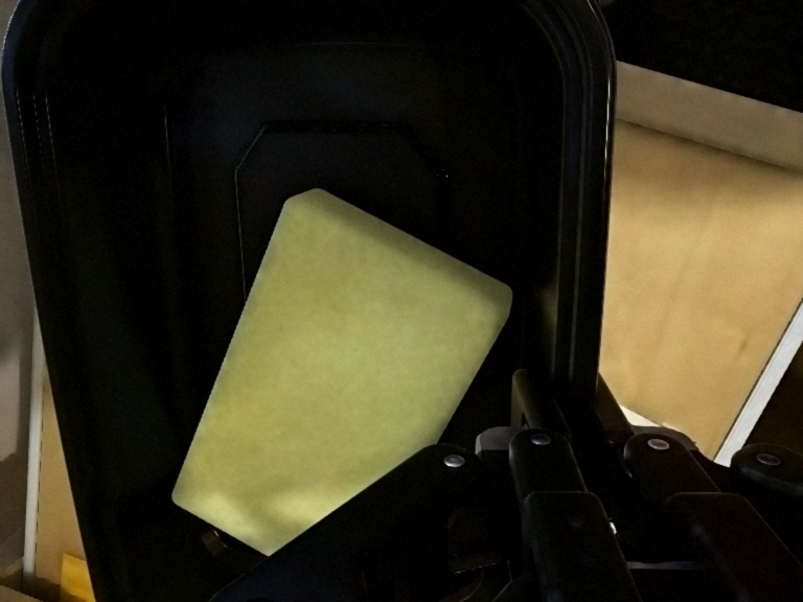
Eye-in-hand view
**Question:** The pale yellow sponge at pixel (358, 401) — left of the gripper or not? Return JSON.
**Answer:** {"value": true}

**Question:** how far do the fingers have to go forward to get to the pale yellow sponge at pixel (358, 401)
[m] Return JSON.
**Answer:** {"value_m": 0.009}

